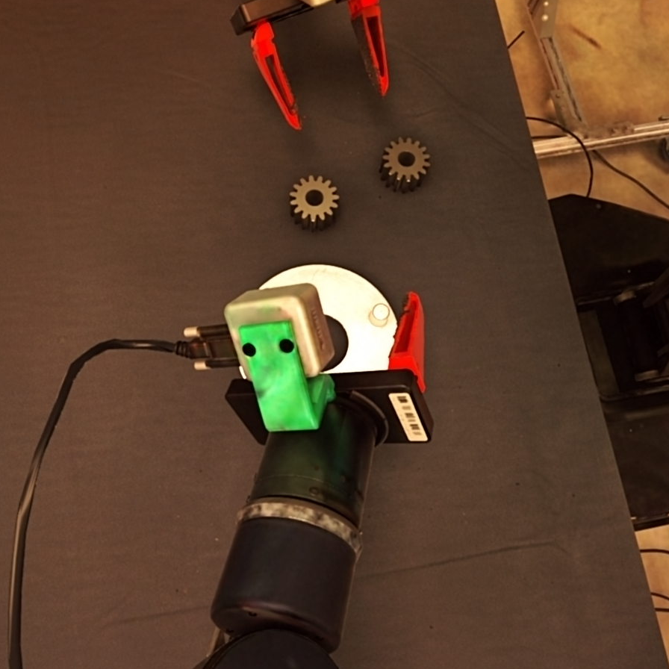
more remote of the spot at pixel (369, 301) and the spot at pixel (664, 152): The spot at pixel (664, 152).
the planetary gear at pixel (387, 170) z-depth: 567 mm.
Distance (the spot at pixel (334, 197), the planetary gear at pixel (387, 170)): 57 mm.
the spot at pixel (55, 347) observed depth: 530 mm.
